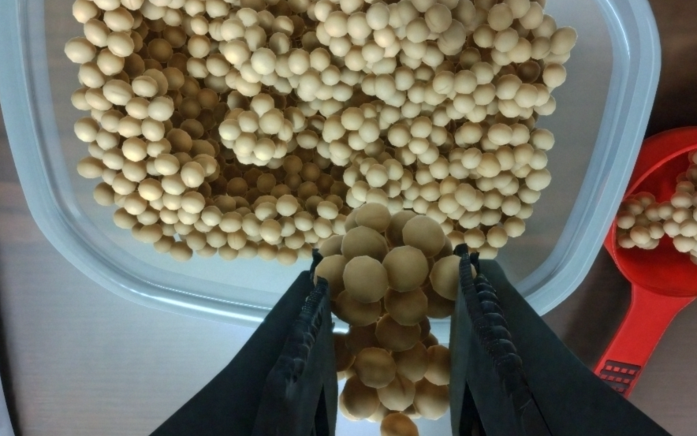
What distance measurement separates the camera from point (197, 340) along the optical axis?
0.862 ft

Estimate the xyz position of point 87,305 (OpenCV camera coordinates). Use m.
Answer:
(-0.127, 0.043, 0.257)

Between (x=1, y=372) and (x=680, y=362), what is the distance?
13.68 inches

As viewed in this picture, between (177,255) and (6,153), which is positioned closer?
(177,255)

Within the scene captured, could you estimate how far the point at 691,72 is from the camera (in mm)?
190

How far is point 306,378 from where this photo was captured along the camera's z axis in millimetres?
61

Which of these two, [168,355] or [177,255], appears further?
[168,355]

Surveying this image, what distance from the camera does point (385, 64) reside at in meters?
0.15

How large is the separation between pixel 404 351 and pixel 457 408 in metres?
0.01

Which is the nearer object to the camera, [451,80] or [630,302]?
[451,80]

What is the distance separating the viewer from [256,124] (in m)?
0.16

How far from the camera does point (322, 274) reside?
81mm

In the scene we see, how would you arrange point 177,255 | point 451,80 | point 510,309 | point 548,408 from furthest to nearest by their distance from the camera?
point 177,255 → point 451,80 → point 510,309 → point 548,408

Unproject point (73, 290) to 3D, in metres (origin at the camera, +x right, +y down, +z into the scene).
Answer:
(-0.131, 0.035, 0.254)

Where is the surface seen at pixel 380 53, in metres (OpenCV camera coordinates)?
(0.009, -0.046, 0.144)

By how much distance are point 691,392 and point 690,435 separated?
3.2 cm

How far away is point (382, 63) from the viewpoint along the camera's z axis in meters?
0.15

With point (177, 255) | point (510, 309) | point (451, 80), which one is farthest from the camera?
point (177, 255)

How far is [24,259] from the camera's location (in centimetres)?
24.8

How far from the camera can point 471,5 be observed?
0.14m

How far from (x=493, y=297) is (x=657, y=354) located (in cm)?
22.7

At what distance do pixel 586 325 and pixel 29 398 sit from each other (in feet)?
0.96

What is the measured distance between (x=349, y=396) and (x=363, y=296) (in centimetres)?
2.4
